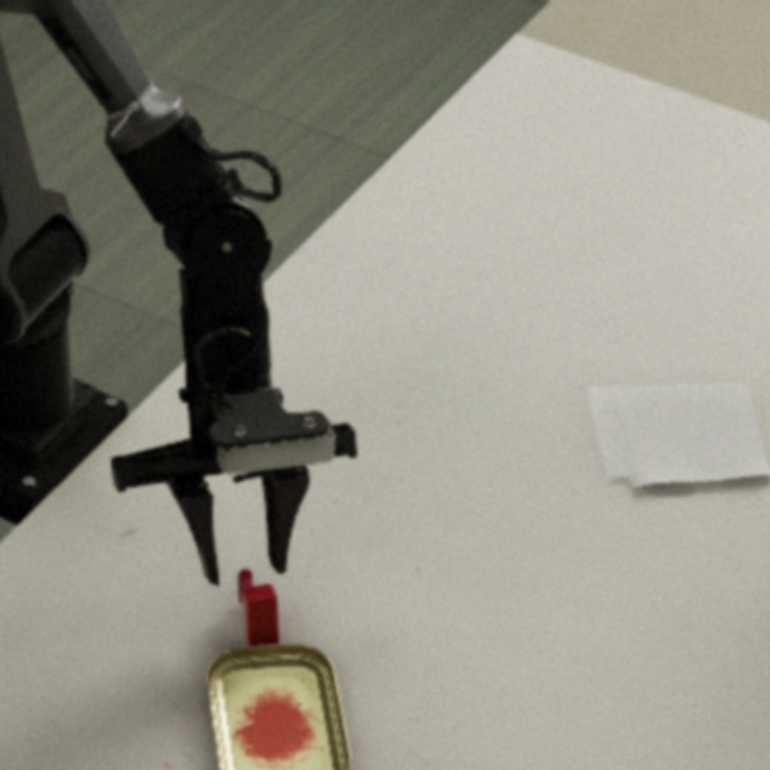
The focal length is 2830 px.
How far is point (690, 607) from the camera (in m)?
1.966
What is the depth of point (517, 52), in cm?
249.4
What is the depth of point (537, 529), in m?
2.019
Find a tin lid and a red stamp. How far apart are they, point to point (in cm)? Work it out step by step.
Tin lid: pixel (287, 711), depth ≈ 186.8 cm
Red stamp: pixel (267, 610), depth ≈ 189.3 cm
Offset across the image ≈ 6.7 cm
Depth offset = 189.3 - 186.8 = 2.5 cm
Straight-line distance = sqrt(offset across the image^2 + depth offset^2) = sqrt(6.7^2 + 2.5^2) = 7.2 cm
